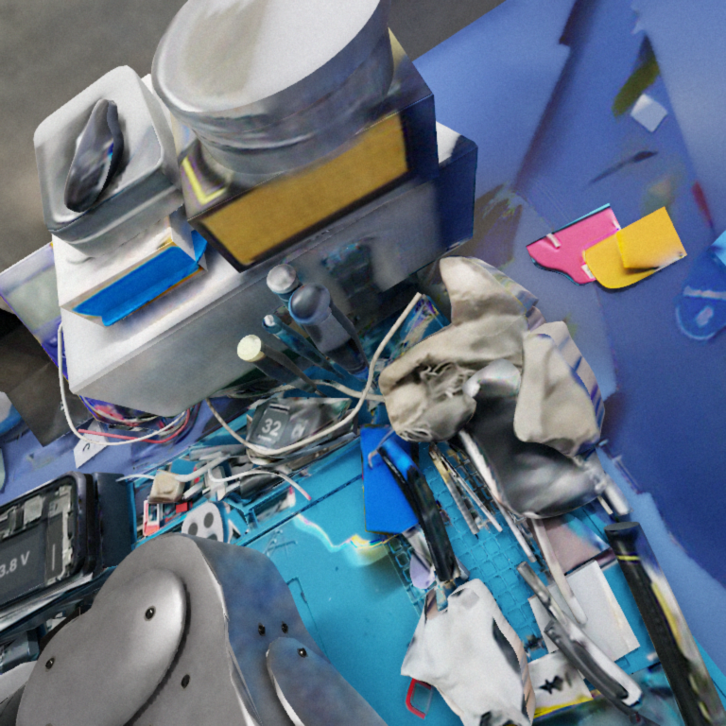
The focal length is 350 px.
Operator: Of the two, the crumpled cloth located at [433, 390] and the spot at pixel [597, 223], which one is farther back? Format: JSON
Robot: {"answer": "spot at pixel [597, 223]"}
Operator: How far back from the lens is the grey box located at [368, 276], in millimeters? Format: JSON
Robot: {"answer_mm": 215}
Operator: Find the depth of the spot at pixel [488, 401]. Give it in millimeters. Format: JSON
Robot: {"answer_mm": 203}
